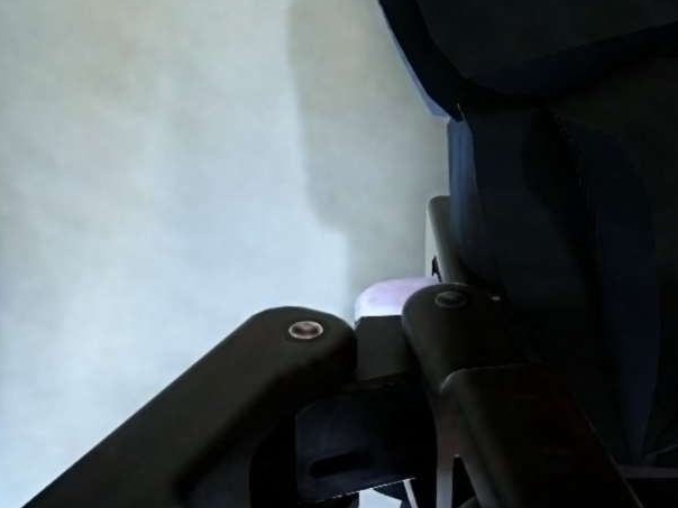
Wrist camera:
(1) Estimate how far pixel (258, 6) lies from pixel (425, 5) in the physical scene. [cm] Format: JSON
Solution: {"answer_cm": 6.3}
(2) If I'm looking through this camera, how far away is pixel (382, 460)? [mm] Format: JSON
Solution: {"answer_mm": 123}
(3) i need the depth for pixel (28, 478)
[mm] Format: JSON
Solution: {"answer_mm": 234}
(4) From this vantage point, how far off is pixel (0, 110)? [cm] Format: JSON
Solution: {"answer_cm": 18.4}
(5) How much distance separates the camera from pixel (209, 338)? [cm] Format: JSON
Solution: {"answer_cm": 21.2}
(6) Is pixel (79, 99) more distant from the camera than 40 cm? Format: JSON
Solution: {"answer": false}
